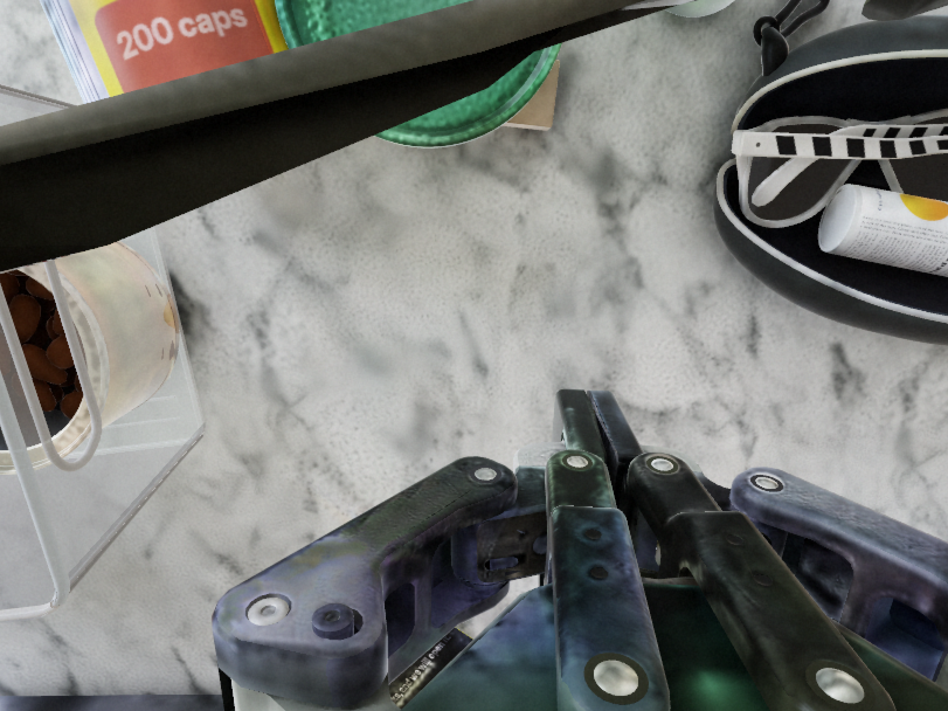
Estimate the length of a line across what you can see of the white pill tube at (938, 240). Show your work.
Physical size ≈ 2.8 cm
Endpoints: (933, 273), (946, 202)
Apparent size = √((946 - 933)² + (273 - 202)²) = 72 px
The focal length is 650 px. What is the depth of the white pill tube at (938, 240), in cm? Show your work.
Depth = focal length · physical size / apparent size = 650 · 2.8 / 72 = 25.3 cm
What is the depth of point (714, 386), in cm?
30.3
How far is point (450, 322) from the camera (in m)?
0.293
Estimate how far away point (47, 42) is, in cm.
26.0
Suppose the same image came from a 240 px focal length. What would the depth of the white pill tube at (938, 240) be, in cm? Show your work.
Depth = focal length · physical size / apparent size = 240 · 2.8 / 72 = 9.3 cm
